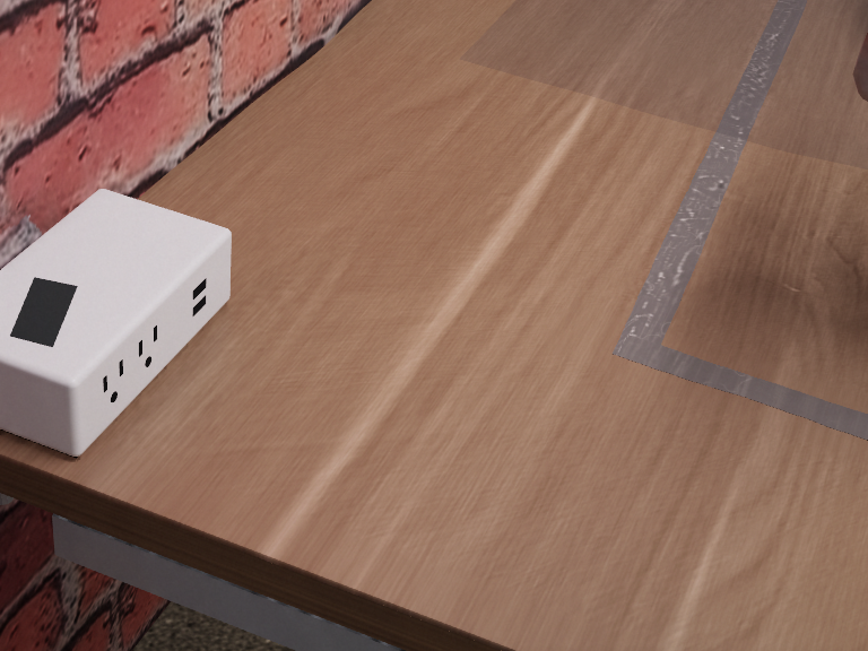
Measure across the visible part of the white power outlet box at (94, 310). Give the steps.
Actual size: about 8.5 cm
Edges: (28, 247), (159, 371)
Size in pixels = sqrt((159 - 28)^2 + (371 - 247)^2) = 180 px
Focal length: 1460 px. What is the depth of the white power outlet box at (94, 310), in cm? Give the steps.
Depth = focal length * actual size / size in pixels = 1460 * 8.5 / 180 = 68.9 cm
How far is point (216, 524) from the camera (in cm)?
61.8
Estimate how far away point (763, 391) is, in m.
0.730
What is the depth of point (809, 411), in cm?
72.1
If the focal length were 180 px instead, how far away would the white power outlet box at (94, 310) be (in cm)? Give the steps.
Depth = focal length * actual size / size in pixels = 180 * 8.5 / 180 = 8.5 cm
